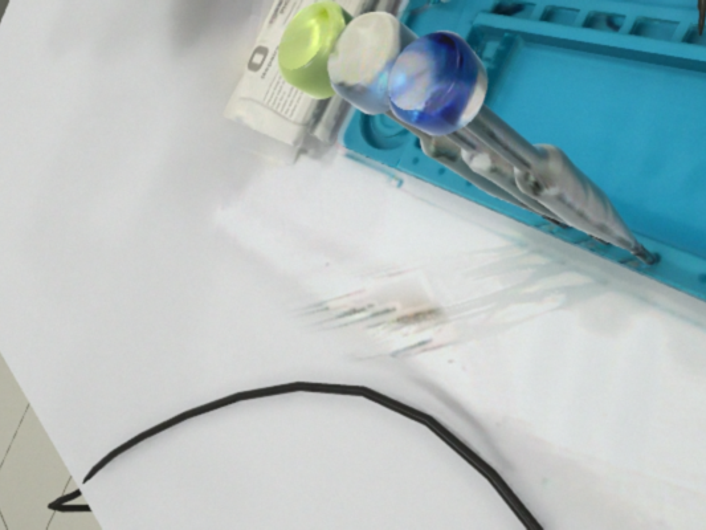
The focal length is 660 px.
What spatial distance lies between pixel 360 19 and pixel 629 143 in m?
0.134

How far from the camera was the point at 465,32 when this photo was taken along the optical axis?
27.6 cm

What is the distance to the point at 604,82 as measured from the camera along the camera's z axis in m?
0.230

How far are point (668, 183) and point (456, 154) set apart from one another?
8.7 centimetres

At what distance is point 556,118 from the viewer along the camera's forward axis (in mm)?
239

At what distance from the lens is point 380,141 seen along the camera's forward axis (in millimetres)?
295

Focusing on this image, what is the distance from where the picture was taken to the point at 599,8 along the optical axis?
236mm

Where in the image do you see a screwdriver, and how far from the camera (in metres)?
[355,82], 0.116 metres

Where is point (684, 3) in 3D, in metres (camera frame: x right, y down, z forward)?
(0.111, -0.087, 0.218)

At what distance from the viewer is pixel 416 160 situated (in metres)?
0.266

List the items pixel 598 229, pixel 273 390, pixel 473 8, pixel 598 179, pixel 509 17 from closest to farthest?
pixel 598 229 → pixel 598 179 → pixel 509 17 → pixel 473 8 → pixel 273 390

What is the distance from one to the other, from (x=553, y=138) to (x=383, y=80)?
0.463ft

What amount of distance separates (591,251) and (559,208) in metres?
0.070

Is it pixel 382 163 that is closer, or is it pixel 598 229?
pixel 598 229

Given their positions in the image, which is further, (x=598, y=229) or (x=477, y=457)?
(x=477, y=457)

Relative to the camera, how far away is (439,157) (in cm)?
16.1

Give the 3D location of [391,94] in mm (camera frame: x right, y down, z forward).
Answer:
(7, -29, 112)

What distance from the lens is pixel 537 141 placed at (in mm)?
242
